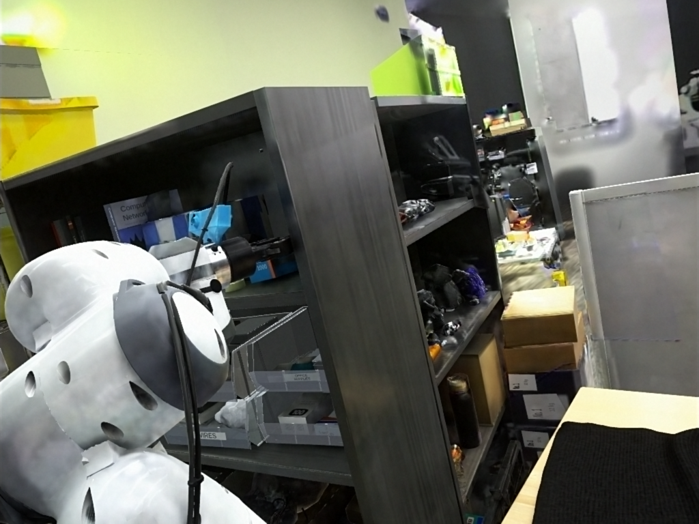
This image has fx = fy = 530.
Q1. Say the depth of the spot at column 478, row 355. (Unit: metres) Answer in JSON.
A1. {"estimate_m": 1.72}

Q2. Camera distance of the brown carton @ column 536, row 310, in metres? Answer in JSON.
A2. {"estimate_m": 1.81}

Q3. How far are the brown carton @ column 536, row 310 and the dark carton @ column 548, row 402 from each other, in metres? Answer in JSON.
A3. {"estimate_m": 0.32}

